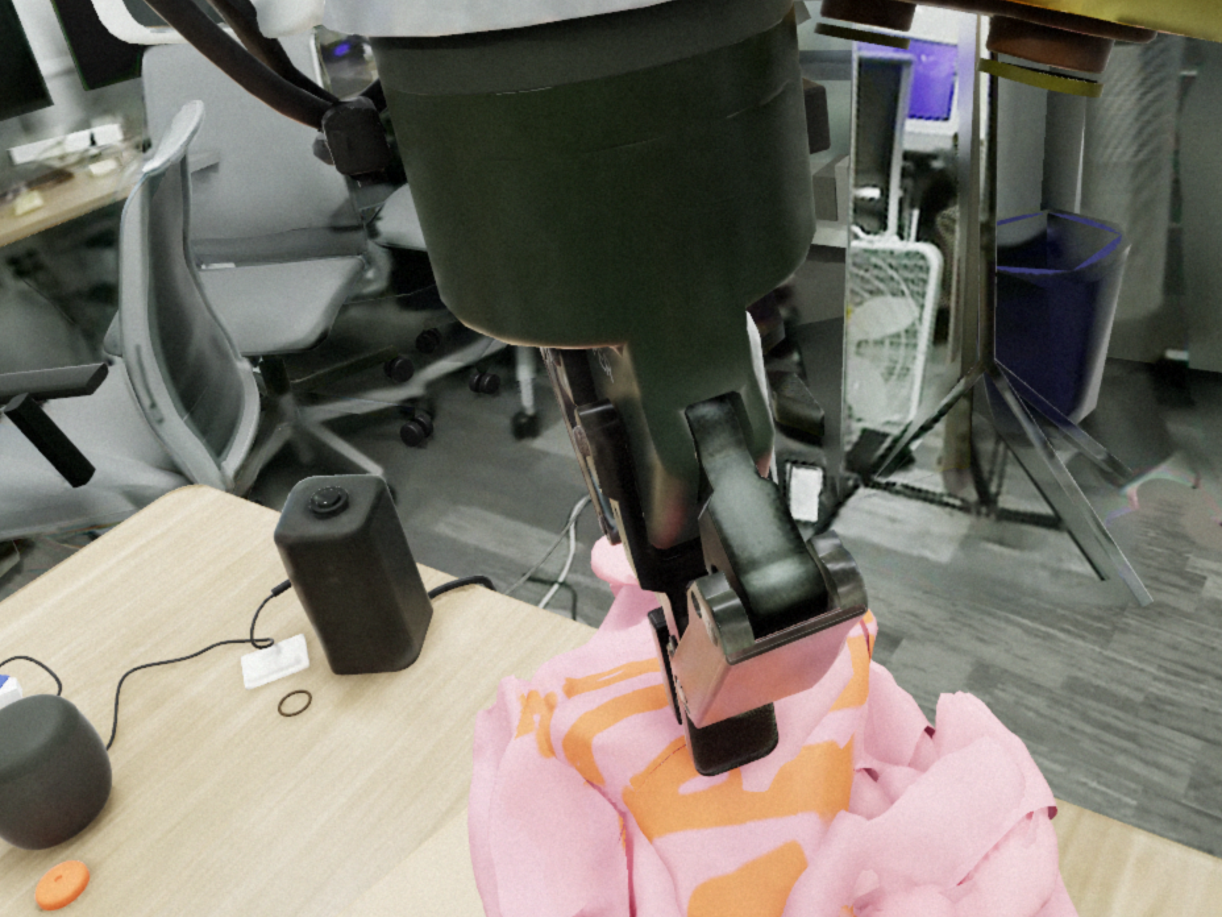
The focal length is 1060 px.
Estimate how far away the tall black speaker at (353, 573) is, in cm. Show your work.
Real size ≈ 19.3 cm
Edges: (316, 475), (391, 671)
Size in the image = √((391 - 316)² + (671 - 475)²) = 210 px
Distance = focal length · real size / size in the image = 1060 · 19.3 / 210 = 97.4 cm
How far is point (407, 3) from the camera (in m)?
0.151
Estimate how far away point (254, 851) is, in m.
0.829
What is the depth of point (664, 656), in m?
0.253
